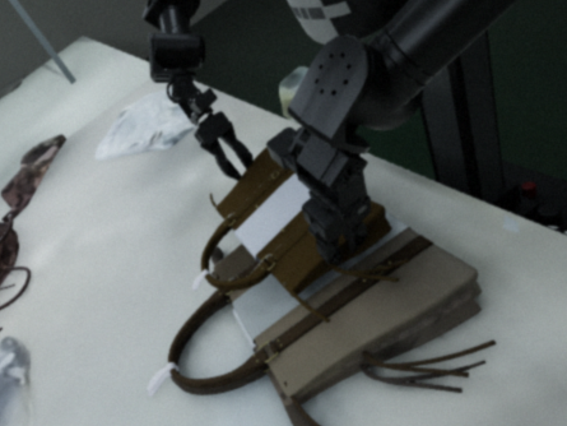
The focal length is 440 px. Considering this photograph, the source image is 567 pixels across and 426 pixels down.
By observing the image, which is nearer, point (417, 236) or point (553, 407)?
point (553, 407)

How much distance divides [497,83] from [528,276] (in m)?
1.934

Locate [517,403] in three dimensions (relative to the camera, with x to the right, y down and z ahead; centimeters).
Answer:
(29.5, 25.6, 61.8)

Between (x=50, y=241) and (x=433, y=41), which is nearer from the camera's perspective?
(x=433, y=41)

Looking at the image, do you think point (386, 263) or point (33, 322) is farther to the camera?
point (33, 322)

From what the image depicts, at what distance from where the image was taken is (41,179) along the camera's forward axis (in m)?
2.113

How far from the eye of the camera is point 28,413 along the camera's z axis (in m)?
0.902

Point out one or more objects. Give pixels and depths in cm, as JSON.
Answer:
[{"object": "plastic bag", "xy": [149, 132], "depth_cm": 189.3}, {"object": "dark brown bag", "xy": [26, 176], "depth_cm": 207.6}]

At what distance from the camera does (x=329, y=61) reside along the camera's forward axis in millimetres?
493

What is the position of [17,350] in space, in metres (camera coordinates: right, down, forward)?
(-0.743, 0.382, 1.065)

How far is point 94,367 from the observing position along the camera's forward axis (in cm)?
94.7

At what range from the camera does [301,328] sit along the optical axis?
2.496 feet

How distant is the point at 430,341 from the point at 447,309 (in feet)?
0.204

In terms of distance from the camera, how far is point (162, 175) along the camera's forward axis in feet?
5.098

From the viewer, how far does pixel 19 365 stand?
1019 millimetres

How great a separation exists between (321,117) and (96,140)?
1.987m

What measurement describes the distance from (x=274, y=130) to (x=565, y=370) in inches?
40.15

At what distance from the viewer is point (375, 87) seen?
48.4 centimetres
